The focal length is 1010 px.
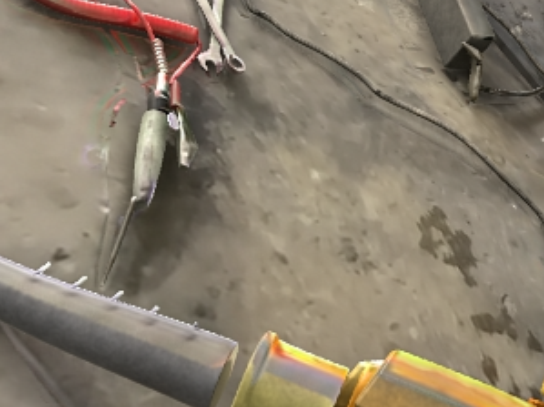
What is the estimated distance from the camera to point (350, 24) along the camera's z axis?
101.1cm

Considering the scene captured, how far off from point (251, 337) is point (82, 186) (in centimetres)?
16.1

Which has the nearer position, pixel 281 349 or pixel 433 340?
pixel 281 349

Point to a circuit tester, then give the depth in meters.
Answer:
(146, 180), 0.733 meters

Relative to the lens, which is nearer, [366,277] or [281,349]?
[281,349]

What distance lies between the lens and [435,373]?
1.915 feet

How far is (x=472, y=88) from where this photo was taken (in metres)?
1.021

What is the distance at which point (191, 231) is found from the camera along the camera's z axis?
2.455ft

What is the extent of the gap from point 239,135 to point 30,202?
205 mm

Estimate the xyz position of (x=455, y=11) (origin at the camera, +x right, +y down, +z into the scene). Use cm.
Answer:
(18.8, -19.6, 103.7)

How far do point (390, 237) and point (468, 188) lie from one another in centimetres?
13.2

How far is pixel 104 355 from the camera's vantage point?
592 millimetres

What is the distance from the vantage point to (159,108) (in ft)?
2.553

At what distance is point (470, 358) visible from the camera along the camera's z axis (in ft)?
2.654

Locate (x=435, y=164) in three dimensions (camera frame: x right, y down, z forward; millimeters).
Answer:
(152, -36, 940)

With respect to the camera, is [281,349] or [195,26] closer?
[281,349]

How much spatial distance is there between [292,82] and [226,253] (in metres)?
0.222

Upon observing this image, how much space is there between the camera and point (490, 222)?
0.927 m
